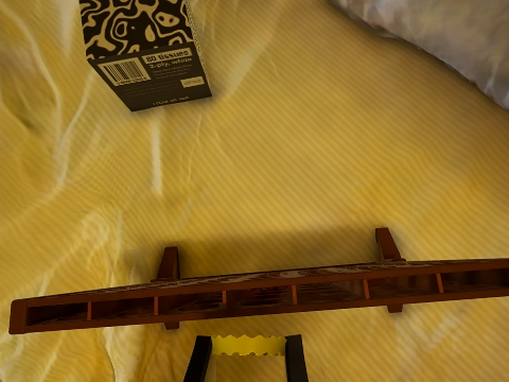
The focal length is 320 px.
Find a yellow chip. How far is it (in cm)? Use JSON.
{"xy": [248, 347], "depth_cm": 11.5}
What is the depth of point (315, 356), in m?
0.373
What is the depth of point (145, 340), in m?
0.352
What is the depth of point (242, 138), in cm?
42.8
